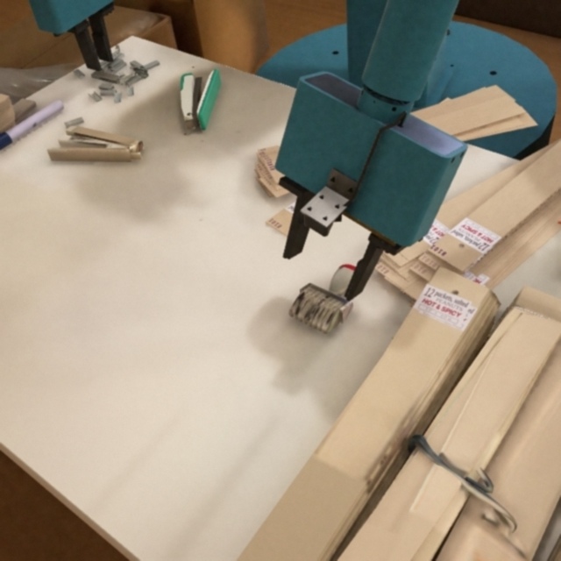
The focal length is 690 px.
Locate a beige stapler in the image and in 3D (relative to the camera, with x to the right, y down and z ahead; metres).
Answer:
(79, 147), at (-0.257, -0.170, 0.883)

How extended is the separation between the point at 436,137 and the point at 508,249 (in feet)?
0.727

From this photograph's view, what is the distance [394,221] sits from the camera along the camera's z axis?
0.550m

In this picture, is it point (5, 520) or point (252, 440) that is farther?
point (5, 520)

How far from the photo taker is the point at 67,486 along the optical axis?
1.875 feet

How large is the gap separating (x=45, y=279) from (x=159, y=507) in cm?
31.2

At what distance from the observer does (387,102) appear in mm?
522

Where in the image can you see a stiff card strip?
[490,216]

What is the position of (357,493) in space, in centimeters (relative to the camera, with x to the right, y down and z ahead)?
(5.4, 15.0, 48.6)

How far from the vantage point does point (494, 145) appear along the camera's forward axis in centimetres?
111.5

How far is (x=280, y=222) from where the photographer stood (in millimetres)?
774

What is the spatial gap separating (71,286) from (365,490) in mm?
401

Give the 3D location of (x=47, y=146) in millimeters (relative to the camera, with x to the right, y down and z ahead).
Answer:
(-312, -179, 926)

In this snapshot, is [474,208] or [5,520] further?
[5,520]

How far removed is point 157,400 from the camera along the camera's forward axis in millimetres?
623

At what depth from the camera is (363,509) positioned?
495 millimetres

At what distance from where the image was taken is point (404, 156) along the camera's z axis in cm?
52.5

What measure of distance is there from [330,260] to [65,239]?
0.305m

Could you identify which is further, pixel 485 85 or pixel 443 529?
pixel 485 85
